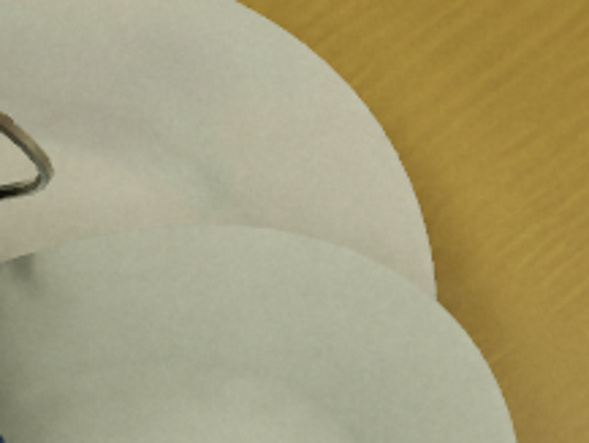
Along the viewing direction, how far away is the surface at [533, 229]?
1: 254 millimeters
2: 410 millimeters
2: 410 millimeters
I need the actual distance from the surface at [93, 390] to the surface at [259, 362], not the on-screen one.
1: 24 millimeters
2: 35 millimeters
2: 35 millimeters
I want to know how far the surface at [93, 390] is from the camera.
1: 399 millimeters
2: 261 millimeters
1: 399 millimeters
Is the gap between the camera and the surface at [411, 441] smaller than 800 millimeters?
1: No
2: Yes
2: Yes
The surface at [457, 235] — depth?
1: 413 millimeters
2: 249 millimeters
1: 413 millimeters
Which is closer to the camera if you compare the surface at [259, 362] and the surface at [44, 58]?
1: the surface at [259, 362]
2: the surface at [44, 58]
1: the surface at [259, 362]
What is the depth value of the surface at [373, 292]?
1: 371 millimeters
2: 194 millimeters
1: 371 millimeters
